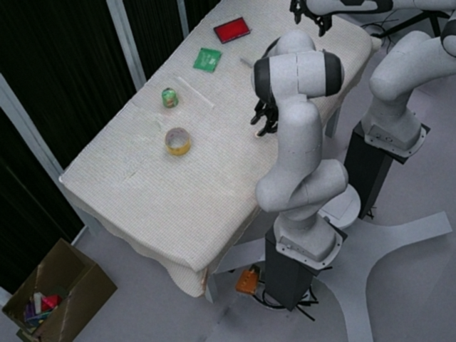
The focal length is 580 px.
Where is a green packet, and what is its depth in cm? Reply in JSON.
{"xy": [210, 58], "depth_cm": 219.2}
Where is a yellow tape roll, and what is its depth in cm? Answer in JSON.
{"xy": [173, 130], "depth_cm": 201.7}
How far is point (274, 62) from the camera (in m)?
1.34
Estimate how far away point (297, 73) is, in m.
1.36
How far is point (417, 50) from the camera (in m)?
1.60
